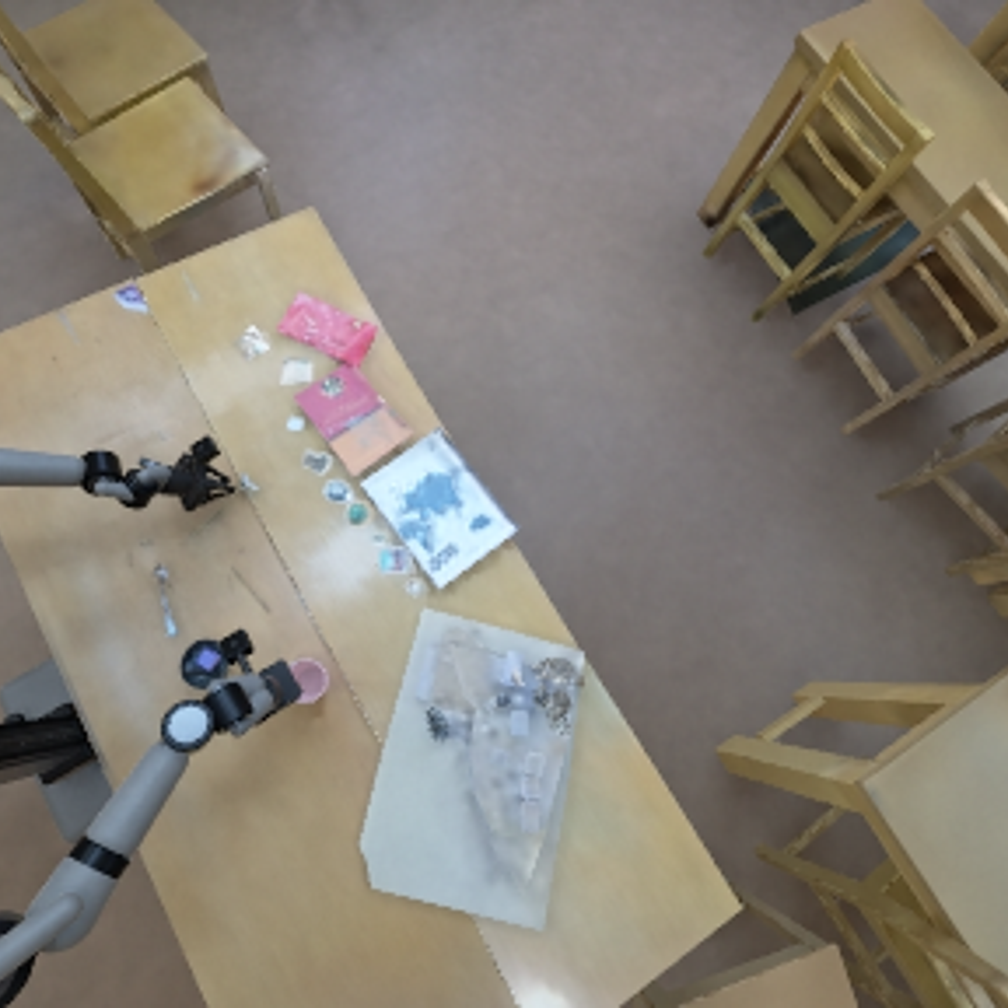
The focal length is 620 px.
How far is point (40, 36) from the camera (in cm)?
188.0
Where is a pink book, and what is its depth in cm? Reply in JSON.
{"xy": [355, 425], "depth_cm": 134.2}
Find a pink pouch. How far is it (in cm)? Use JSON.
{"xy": [316, 323], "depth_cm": 140.7}
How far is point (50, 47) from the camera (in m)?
1.873
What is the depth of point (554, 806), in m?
1.190
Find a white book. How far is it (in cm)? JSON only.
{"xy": [411, 498], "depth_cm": 129.6}
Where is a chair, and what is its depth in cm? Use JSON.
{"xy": [183, 134], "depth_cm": 186.1}
